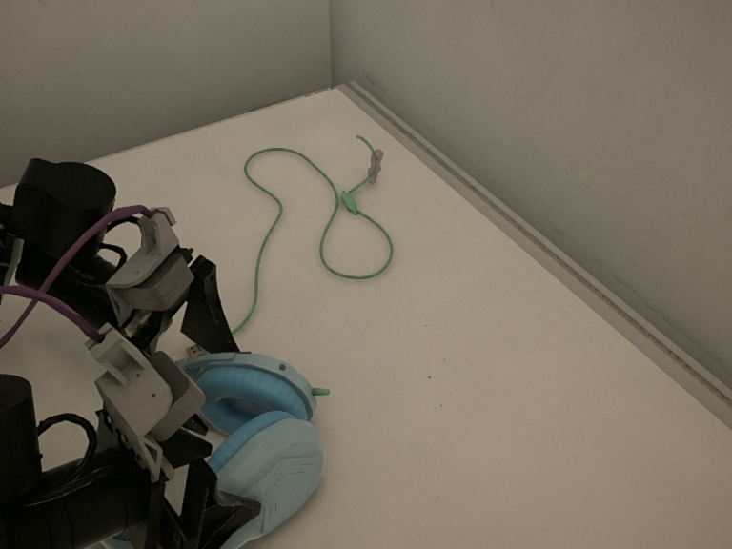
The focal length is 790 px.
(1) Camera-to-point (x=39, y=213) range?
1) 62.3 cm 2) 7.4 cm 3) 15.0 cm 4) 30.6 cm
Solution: 1
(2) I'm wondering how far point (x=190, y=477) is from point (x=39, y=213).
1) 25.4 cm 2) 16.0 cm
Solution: 1
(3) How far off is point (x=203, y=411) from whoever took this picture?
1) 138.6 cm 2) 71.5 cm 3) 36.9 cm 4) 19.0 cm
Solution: 2
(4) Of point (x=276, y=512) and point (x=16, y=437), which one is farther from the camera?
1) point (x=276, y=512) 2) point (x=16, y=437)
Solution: 1
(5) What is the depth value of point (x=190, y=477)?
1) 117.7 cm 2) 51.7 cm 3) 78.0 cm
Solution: 2
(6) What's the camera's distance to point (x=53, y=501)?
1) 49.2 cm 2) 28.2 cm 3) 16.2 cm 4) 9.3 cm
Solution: 1
